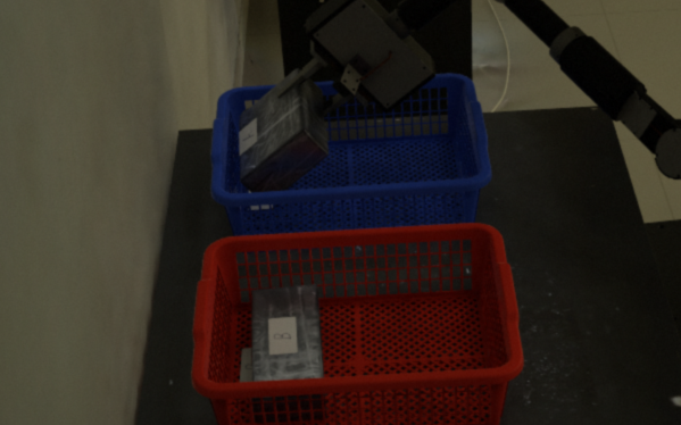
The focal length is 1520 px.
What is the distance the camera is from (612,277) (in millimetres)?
1801

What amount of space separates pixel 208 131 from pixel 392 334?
1.769 feet

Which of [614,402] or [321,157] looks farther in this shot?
[321,157]

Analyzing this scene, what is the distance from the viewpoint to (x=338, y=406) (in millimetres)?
1632

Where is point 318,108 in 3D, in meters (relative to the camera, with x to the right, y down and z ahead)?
(-0.027, -0.132, 1.930)

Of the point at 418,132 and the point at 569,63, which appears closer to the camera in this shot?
the point at 569,63

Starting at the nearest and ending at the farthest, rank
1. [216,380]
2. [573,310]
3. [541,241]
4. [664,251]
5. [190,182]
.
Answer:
[216,380] → [573,310] → [541,241] → [190,182] → [664,251]

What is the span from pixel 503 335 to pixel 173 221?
53.2 cm

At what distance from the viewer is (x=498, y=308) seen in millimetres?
1640

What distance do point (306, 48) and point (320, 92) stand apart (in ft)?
4.522

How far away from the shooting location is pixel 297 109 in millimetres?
1875

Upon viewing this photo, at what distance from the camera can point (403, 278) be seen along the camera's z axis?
1.824 metres

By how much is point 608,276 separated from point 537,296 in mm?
93

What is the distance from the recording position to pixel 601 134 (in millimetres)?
2064

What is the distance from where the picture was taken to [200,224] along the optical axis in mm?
1945

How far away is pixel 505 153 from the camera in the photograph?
2.039 m

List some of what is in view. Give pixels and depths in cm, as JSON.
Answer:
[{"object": "black package", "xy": [274, 130], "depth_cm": 188.4}, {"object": "red basket", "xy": [209, 351], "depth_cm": 160.3}, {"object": "blue basket", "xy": [225, 165], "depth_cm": 190.1}]

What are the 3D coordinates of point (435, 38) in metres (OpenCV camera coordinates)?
(0.209, -0.382, 3.327)
